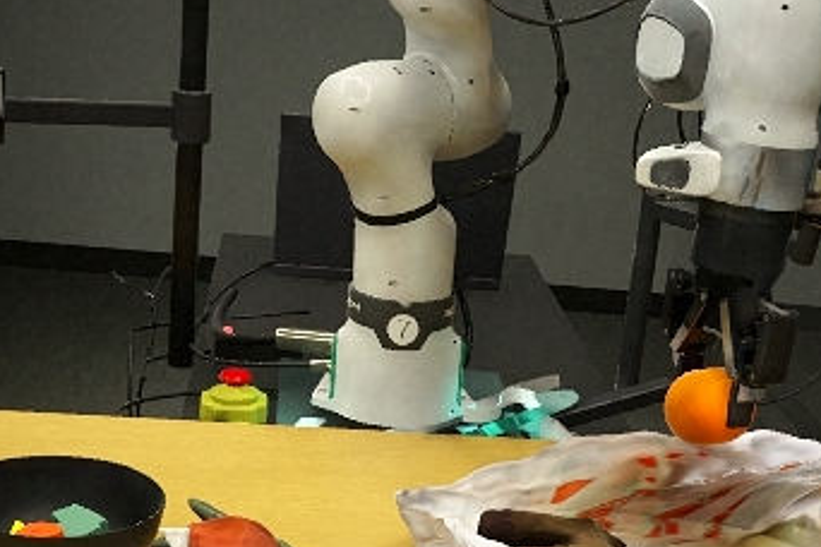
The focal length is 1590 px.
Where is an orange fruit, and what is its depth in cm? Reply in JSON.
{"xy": [702, 411], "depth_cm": 125.2}
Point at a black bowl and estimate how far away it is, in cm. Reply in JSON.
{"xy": [123, 502], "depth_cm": 130.6}
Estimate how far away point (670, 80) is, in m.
1.210
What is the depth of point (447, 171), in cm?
240.7
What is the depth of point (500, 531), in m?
1.311
